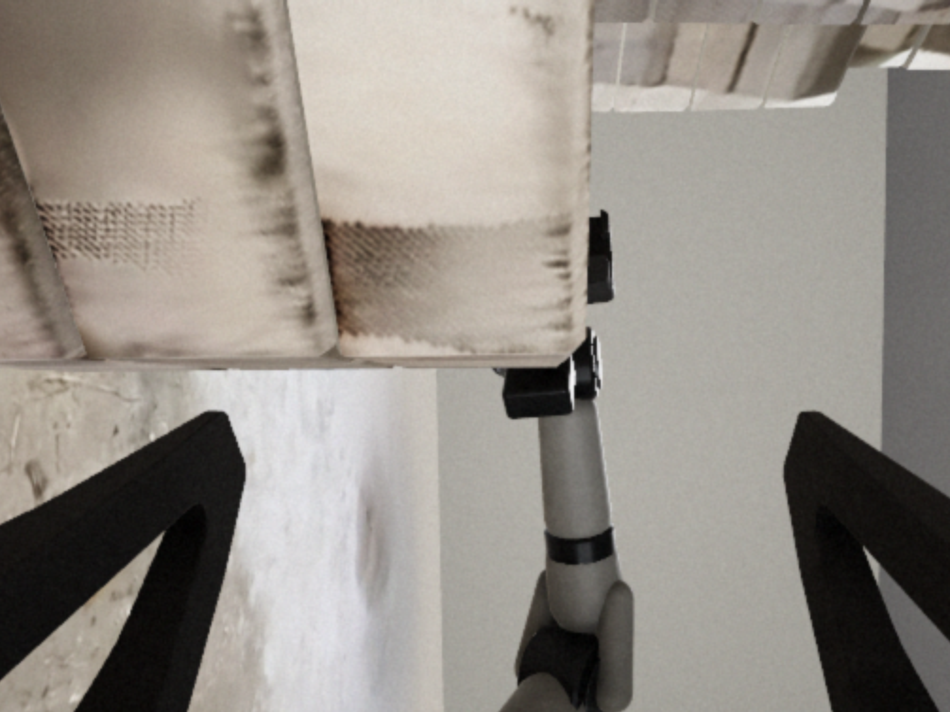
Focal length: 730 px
Straight-line range from the fingertips to the spot at pixel (12, 282): 17 centimeters.
From the fingertips, the distance to the spot at pixel (316, 70) comes to 11 centimeters.
Distance from the fingertips to the spot at pixel (548, 323): 9 centimeters.
